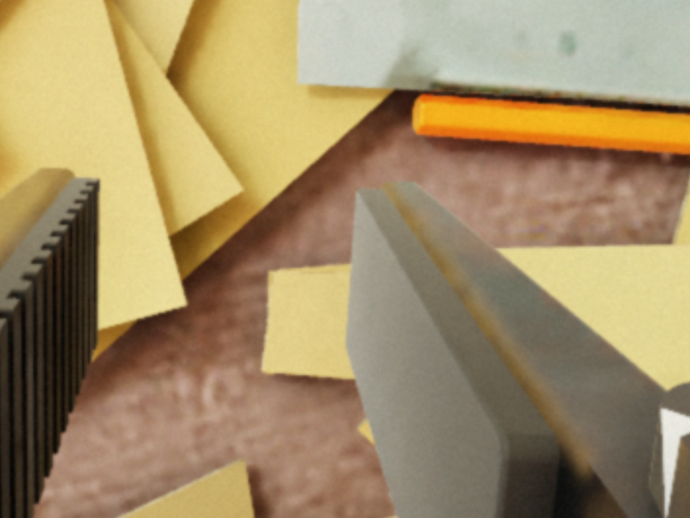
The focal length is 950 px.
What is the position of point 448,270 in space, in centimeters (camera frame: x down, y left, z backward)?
(0.1, -0.9, -8.1)

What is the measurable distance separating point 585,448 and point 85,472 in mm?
131

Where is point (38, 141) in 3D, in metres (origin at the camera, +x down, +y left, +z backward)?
(-0.018, 0.048, -0.146)

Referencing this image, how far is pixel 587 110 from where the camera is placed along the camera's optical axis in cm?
16.9

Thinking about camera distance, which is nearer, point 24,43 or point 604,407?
point 604,407

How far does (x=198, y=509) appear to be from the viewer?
16.6cm

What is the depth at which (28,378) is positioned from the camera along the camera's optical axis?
72 mm

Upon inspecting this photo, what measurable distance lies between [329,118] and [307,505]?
0.226ft

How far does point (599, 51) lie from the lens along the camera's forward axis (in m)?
0.166

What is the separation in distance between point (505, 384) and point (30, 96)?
0.109m

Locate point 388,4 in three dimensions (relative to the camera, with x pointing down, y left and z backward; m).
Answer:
(-0.043, -0.007, -0.158)

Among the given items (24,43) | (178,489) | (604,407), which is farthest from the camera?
(178,489)

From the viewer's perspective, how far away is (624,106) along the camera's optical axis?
0.176 meters

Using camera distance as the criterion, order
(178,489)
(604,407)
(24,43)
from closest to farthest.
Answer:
(604,407)
(24,43)
(178,489)

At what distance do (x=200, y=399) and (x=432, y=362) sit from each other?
104mm

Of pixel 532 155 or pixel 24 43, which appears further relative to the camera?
pixel 532 155

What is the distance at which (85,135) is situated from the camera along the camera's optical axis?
0.147 m

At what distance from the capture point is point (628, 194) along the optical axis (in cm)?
17.8

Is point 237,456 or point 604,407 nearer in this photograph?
point 604,407

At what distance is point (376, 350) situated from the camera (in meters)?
0.095

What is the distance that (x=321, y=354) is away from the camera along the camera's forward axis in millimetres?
166

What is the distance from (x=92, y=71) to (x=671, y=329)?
0.110m

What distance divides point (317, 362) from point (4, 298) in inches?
4.00
